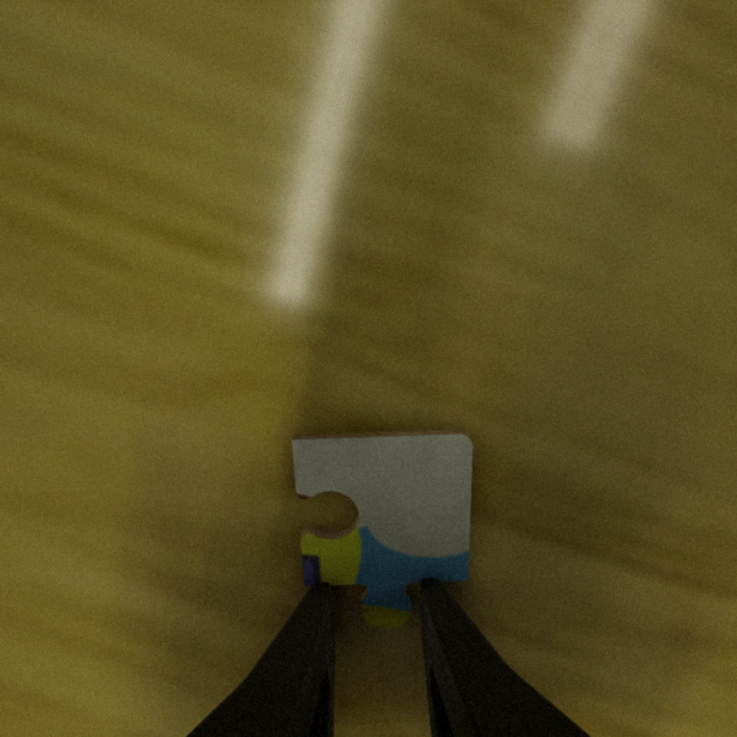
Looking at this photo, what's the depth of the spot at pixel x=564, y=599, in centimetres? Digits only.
10.4
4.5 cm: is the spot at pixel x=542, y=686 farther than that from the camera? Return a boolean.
true
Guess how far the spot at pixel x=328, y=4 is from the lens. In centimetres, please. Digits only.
7.1
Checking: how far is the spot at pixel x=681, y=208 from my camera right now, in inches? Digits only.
3.1
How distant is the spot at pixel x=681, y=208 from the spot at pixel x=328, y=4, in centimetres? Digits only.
5.8
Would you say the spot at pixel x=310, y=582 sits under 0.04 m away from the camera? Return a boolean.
false
